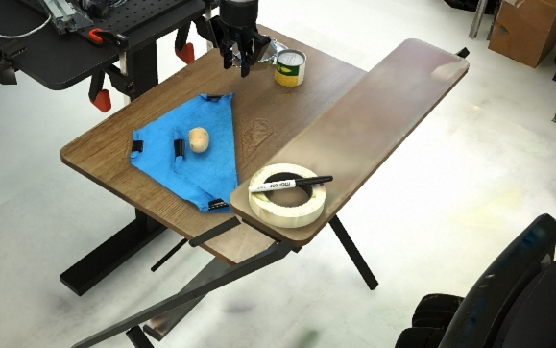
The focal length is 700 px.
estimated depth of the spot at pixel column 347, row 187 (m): 1.1
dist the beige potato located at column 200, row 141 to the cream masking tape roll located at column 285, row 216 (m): 0.3
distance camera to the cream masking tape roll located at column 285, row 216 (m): 1.0
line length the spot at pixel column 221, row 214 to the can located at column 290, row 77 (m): 0.4
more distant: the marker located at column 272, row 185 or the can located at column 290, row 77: can
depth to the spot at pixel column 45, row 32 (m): 1.5
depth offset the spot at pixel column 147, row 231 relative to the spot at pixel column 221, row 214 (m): 0.8
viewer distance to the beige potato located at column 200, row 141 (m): 1.3
